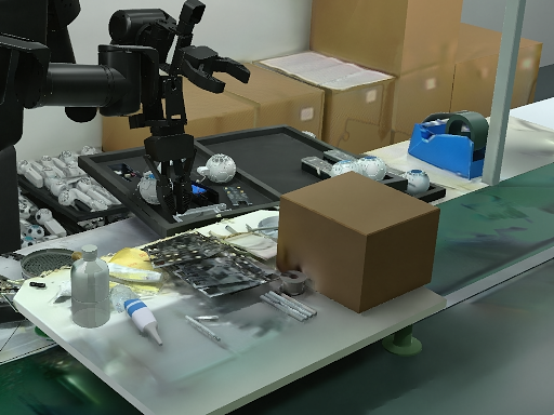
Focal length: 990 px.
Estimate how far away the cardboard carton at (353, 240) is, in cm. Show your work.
Physical size ≈ 28.1 cm
Edge pixels: (279, 209), (431, 274)
Apparent size = √((431 - 279)² + (274 - 209)²) = 165 px
Depth = focal length × physical size / apparent size = 990 × 28.1 / 165 = 168.6 cm
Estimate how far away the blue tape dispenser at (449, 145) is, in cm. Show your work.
Physical size ≈ 14.3 cm
Edge pixels: (443, 169), (458, 114)
Apparent size = √((458 - 443)² + (169 - 114)²) = 57 px
Depth = focal length × physical size / apparent size = 990 × 14.3 / 57 = 248.4 cm
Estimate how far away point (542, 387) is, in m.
1.58
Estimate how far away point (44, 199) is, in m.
3.75
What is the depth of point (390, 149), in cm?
258.2
